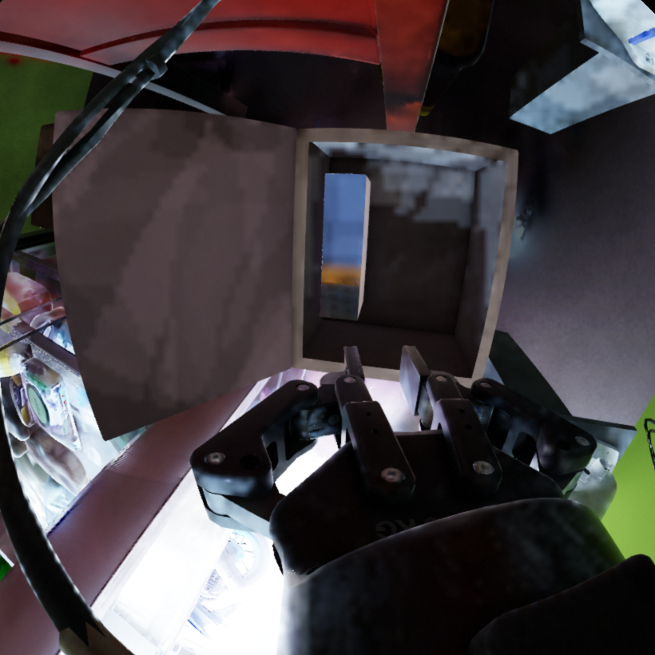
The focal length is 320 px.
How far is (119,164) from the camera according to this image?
160 millimetres

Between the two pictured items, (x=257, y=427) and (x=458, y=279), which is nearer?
(x=257, y=427)

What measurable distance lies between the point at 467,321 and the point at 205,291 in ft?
1.023

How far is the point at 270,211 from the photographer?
263 millimetres

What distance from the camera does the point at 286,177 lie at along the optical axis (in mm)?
263

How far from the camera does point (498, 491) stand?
0.069 metres

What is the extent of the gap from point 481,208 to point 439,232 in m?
0.074

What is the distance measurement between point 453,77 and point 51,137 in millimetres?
791

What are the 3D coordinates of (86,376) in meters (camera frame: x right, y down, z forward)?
(-0.171, 0.034, 0.181)

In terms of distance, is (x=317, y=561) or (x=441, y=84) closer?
(x=317, y=561)

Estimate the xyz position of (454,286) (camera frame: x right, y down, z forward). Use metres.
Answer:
(0.179, -0.059, 0.428)

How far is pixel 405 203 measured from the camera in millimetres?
403

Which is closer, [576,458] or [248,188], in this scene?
[576,458]

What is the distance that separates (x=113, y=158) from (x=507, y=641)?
0.251 meters

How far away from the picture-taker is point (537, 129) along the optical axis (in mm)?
531

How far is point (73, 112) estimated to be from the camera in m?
0.123

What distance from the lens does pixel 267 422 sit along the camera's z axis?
9.7 cm
